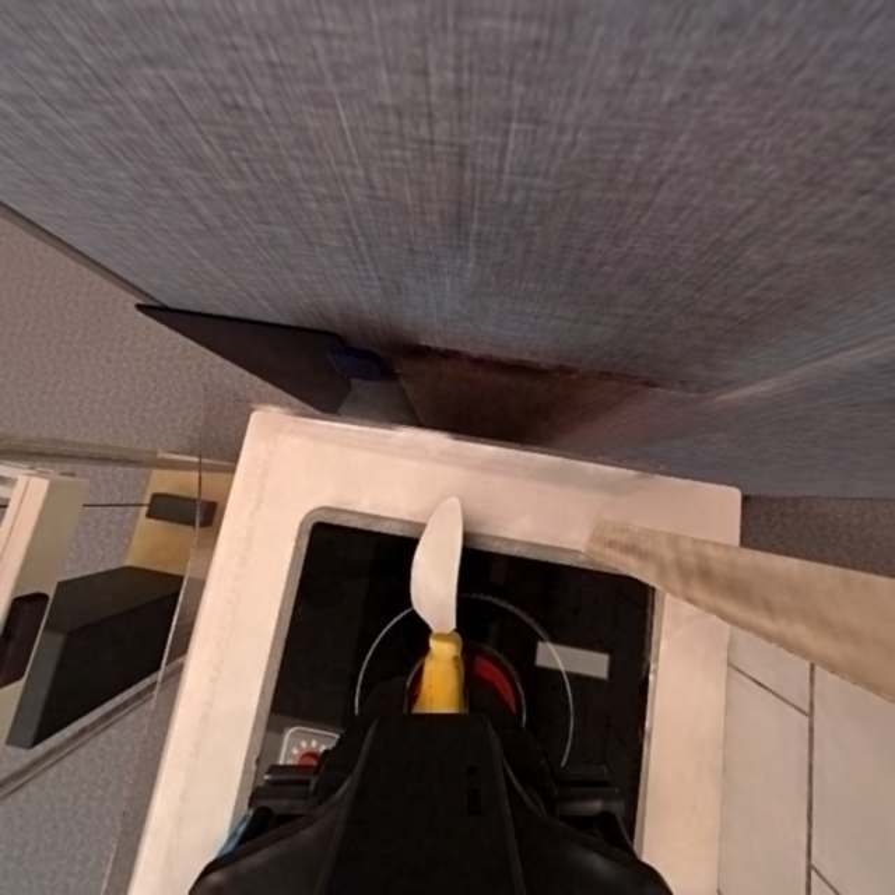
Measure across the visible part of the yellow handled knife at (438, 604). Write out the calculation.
Physical span ≈ 1.9 cm
Opposite edges: (412, 604), (455, 604)
Span in pixels = 455 - 412 = 43 px
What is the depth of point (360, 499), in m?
0.168
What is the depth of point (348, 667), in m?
0.153
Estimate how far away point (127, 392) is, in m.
0.867
